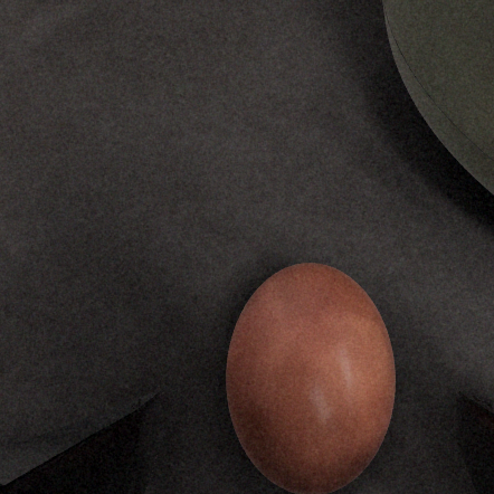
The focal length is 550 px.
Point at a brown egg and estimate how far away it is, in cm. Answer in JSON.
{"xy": [335, 420], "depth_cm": 11.5}
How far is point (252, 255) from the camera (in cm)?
18.0
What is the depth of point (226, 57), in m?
0.228
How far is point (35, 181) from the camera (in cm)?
19.5
